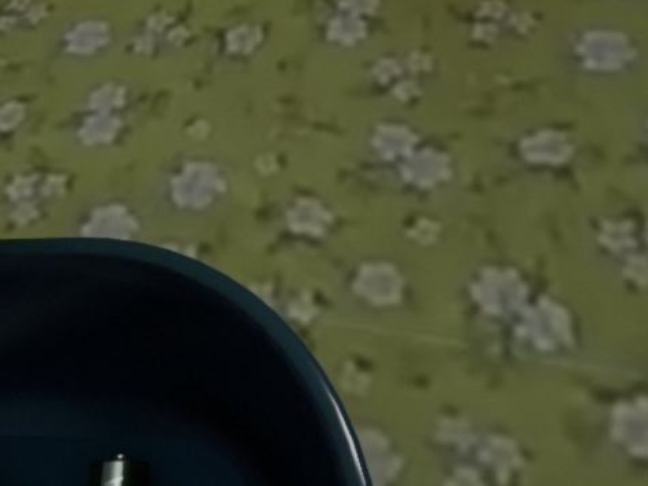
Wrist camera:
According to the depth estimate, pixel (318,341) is twenty-one centimetres from the camera.
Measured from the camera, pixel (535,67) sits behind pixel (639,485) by seven centimetres.
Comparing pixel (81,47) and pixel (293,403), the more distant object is pixel (81,47).
